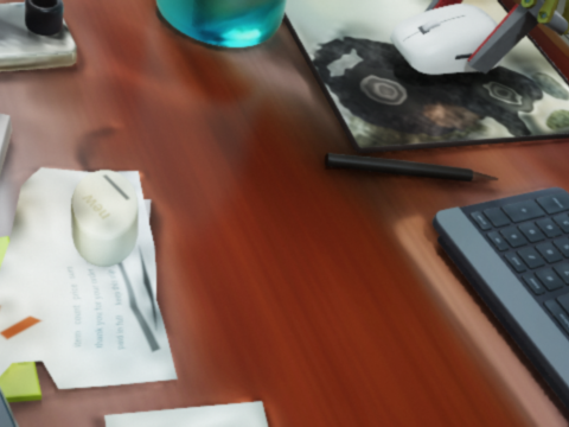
**Hey, which is nearer the camera, point (562, 387) or point (379, 74)?**
Point (562, 387) is closer.

**How far off is the white computer mouse seen at (441, 34) from the white papers seen at (62, 316)?**
Best guess: 36.4 cm.

**Depth to the white papers seen at (62, 316), please.**
I'd say 39.4 cm.

**When you look at this photo, can you tell me which of the two, the white computer mouse seen at (441, 34) or point (7, 326), is positioned farther away from the camera that took it?**
The white computer mouse seen at (441, 34) sits farther back.

**Let me know the depth of point (11, 44).**
The depth is 51.9 cm.

**how far away is point (176, 2) from the camera in this shot**
I'd say 56.9 cm.

**distance from camera to point (51, 195)?**
45.0 cm or so.

